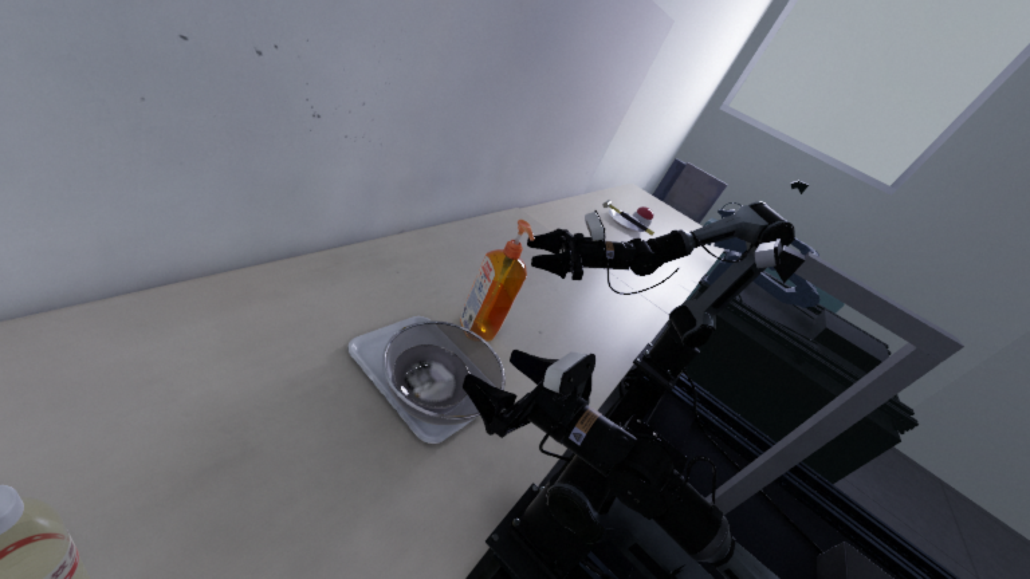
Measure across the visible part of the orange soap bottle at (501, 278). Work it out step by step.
Physical size ≈ 9.5 cm
Edge pixels: (480, 268), (520, 288)
Size in the image = √((520 − 480)² + (288 − 268)²) = 45 px
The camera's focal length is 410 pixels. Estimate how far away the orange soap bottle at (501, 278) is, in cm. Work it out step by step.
Distance = focal length × physical size ÷ size in the image = 410 × 9.5 ÷ 45 = 86.6 cm
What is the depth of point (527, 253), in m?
1.319
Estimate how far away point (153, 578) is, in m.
0.433
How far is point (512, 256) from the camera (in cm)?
80.8
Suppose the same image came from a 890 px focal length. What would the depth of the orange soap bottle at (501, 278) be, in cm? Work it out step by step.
Distance = focal length × physical size ÷ size in the image = 890 × 9.5 ÷ 45 = 187.9 cm
